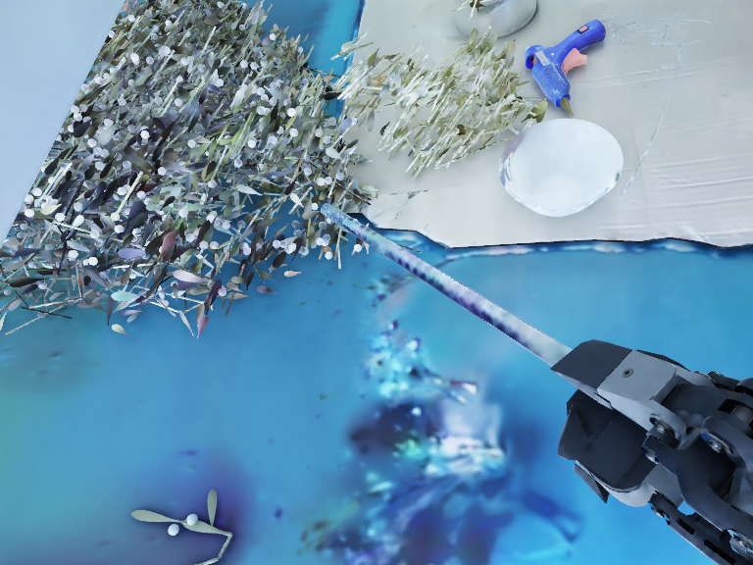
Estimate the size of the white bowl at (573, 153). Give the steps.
Physical span ≈ 11.6 cm
Edge pixels: (512, 197), (609, 132)
Apparent span = √((609 − 512)² + (197 − 132)²) = 117 px
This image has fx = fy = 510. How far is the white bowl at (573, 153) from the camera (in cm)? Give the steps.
Distance from the camera = focal length × physical span ÷ apparent span = 510 × 11.6 ÷ 117 = 50.6 cm
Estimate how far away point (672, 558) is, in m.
0.392
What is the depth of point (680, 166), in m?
0.536
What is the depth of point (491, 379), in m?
0.497
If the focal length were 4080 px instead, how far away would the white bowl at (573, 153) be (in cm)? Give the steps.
Distance from the camera = focal length × physical span ÷ apparent span = 4080 × 11.6 ÷ 117 = 404.5 cm
